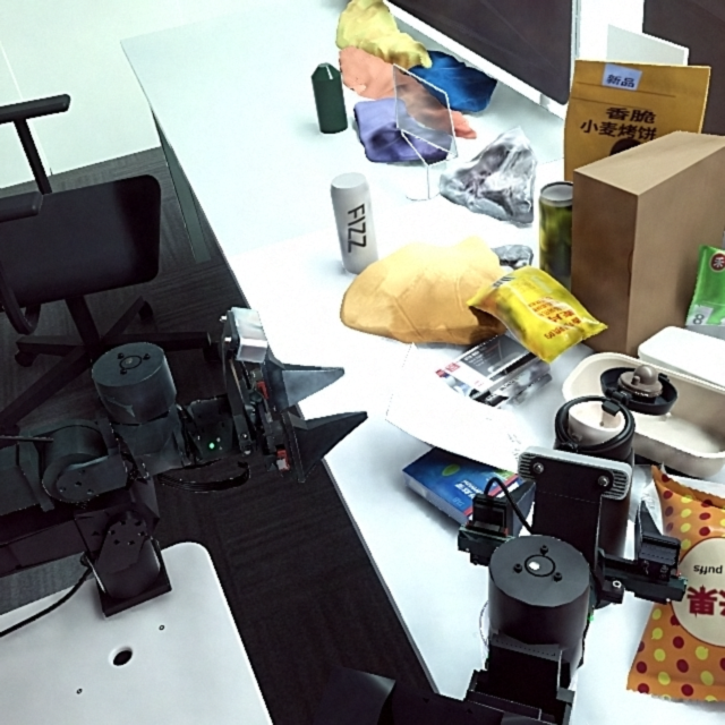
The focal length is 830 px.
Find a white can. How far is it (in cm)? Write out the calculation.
Pixel: (363, 240)
Edge pixels: (336, 226), (374, 219)
Size in pixels = √((374 - 336)² + (226 - 219)²) = 39 px
Physical size ≈ 5.6 cm
Depth = focal length × physical size / size in pixels = 830 × 5.6 / 39 = 119.2 cm
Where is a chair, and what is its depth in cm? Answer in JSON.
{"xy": [124, 221], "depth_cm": 205.3}
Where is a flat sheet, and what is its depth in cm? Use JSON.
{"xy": [497, 436], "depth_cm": 90.6}
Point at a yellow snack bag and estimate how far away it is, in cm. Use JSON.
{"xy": [542, 321], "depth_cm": 95.7}
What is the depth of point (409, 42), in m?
1.87
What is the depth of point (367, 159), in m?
1.56
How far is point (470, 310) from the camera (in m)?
1.06
